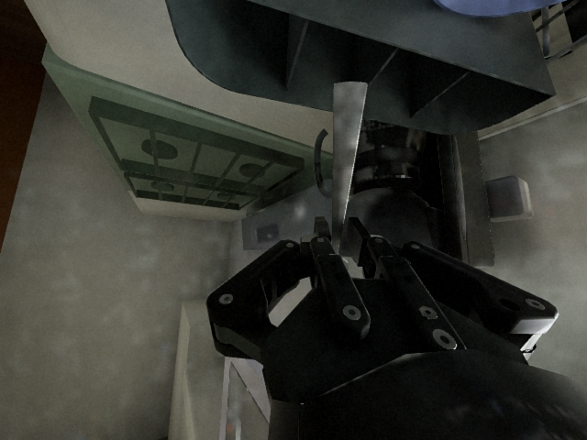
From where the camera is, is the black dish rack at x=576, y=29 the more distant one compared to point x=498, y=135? No
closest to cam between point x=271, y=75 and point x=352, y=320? point x=352, y=320
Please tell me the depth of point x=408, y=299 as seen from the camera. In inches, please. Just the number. 3.0
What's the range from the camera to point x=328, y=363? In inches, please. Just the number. 2.4
